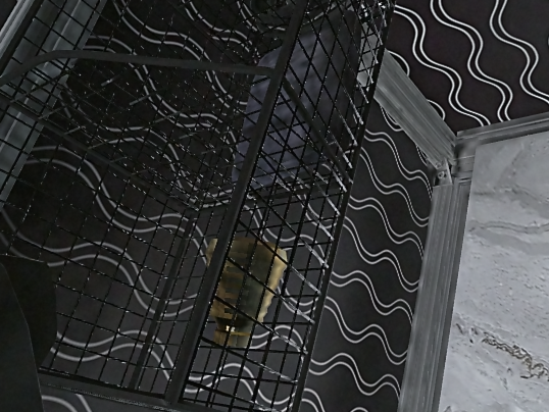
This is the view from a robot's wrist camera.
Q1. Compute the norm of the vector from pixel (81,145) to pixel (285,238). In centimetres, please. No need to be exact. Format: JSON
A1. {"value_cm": 19}

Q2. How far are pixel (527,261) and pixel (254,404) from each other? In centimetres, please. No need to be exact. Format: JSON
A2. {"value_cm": 36}

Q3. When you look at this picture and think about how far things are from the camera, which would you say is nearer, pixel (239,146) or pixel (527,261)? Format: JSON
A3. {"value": "pixel (239,146)"}

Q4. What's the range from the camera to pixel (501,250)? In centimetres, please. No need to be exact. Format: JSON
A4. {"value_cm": 47}

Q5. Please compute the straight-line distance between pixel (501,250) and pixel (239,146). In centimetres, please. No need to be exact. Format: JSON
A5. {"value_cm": 30}

